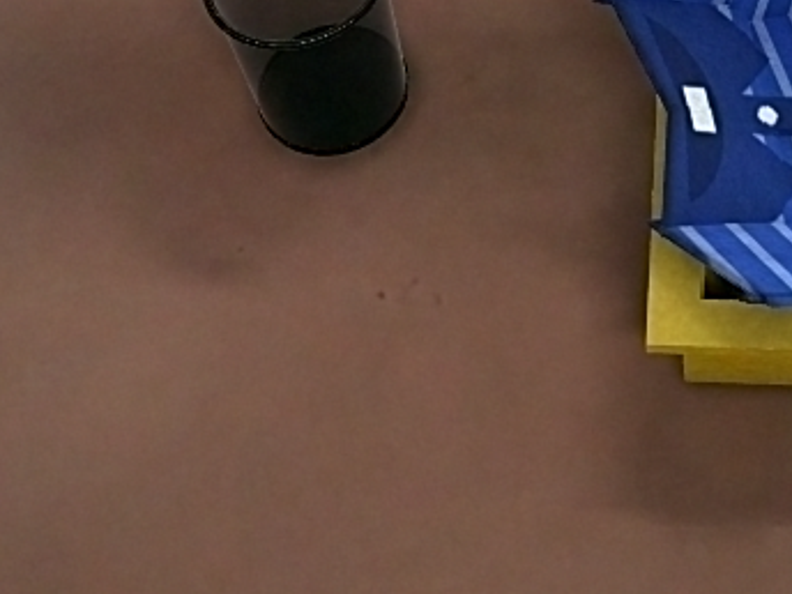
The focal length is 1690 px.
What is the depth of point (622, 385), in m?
0.769
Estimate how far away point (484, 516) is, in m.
0.744
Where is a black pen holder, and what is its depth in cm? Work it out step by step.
Position in the image: (318, 21)
Opposite edges: (230, 41), (393, 13)
Size in pixels = sqrt((393 - 230)^2 + (41 - 13)^2) = 165 px
True size: about 8.0 cm
Depth = focal length * true size / size in pixels = 1690 * 8.0 / 165 = 81.9 cm
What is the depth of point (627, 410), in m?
0.762
